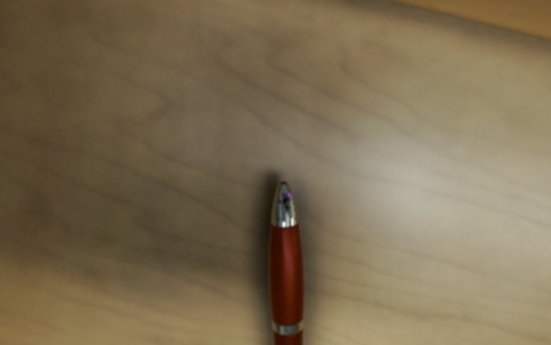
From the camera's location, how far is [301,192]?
19.8 centimetres

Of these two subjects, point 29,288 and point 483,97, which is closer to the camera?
point 483,97

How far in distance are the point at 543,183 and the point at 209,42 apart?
13.4 centimetres

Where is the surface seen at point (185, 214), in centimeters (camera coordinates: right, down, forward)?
(-3.5, 1.6, 20.1)

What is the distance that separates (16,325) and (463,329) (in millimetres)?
179

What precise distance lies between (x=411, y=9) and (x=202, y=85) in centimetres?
7.9

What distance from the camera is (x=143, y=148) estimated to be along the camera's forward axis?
19.5cm

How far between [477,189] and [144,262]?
13.0 centimetres

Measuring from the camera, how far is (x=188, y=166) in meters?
0.196

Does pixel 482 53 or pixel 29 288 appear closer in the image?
pixel 482 53

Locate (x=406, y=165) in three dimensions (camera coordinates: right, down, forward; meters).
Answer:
(0.049, -0.003, 0.194)

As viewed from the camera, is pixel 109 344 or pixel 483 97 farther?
pixel 109 344

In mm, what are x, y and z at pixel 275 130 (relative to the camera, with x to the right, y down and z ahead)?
(0, -16, 192)

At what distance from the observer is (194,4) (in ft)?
0.597

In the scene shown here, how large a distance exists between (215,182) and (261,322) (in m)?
0.060

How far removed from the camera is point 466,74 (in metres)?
0.185

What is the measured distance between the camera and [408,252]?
0.202m

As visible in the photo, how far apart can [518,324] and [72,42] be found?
20.1 cm

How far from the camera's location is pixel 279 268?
19.1 centimetres

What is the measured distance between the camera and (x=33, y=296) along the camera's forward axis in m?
0.211

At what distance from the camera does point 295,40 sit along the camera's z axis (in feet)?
0.603
